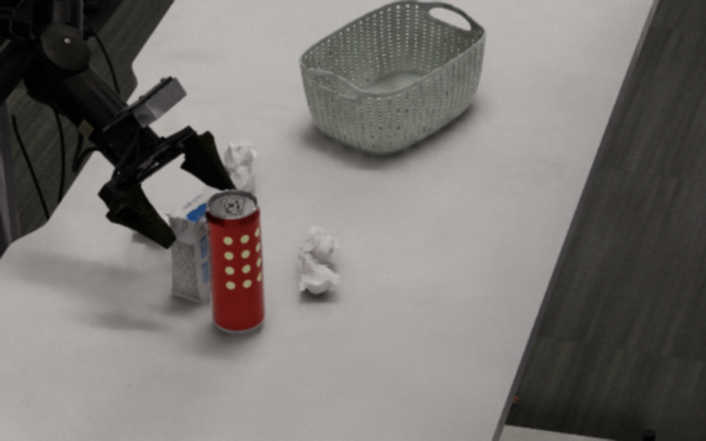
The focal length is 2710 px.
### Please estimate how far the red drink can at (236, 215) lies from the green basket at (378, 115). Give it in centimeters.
37 centimeters

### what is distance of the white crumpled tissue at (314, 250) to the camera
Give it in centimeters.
294 centimeters

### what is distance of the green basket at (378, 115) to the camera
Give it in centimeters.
311 centimeters

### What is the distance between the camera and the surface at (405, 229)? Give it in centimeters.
302 centimeters

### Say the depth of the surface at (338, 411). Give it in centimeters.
274 centimeters

